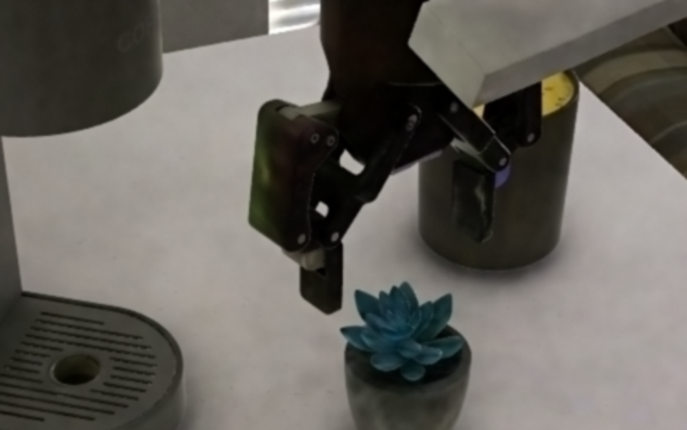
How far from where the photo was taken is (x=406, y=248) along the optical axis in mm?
951

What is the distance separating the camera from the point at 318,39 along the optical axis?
116.3 centimetres

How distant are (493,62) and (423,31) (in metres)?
0.030

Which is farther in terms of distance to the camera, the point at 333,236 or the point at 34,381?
the point at 34,381

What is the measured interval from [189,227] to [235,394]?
155 mm

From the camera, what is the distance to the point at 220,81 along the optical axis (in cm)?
111.2

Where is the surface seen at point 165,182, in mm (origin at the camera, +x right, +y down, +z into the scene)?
(-108, -20, 1008)

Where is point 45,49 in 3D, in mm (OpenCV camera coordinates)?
(-118, -65, 655)

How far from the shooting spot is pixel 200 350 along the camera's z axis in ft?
2.860

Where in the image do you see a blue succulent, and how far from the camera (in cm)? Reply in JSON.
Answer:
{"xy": [392, 385], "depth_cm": 76.7}

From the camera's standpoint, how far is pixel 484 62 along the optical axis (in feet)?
1.899

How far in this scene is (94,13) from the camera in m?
0.657

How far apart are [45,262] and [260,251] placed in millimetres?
122

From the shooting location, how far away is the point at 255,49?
1.150 meters

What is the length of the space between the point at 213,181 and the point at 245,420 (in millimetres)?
224

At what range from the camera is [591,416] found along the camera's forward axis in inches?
32.62
